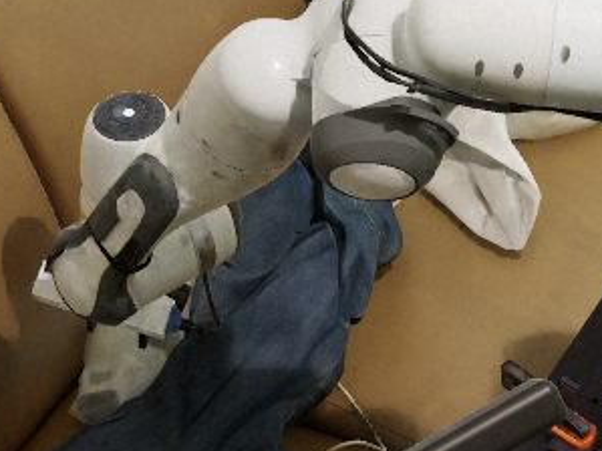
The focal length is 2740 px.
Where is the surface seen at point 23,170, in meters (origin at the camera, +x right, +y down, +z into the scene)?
(-0.281, -0.056, 2.771)

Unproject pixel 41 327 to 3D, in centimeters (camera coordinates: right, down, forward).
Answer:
(-26.9, 10.5, 283.7)

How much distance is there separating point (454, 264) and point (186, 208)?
64.6cm

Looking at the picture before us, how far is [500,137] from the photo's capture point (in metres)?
2.89

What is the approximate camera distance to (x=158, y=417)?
2769mm

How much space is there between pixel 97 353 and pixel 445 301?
37.2cm

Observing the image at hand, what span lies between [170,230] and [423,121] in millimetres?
325

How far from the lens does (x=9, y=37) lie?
2742 millimetres

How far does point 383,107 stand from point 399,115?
1.4 cm

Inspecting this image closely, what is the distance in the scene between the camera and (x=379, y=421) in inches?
111.17

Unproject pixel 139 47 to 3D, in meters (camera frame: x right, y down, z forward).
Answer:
(-0.169, -0.187, 2.874)

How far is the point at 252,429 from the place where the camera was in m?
2.72

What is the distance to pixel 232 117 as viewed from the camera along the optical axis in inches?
87.74

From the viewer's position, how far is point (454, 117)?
293.4 centimetres

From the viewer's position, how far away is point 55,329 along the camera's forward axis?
9.408 feet

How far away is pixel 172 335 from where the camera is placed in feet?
9.54
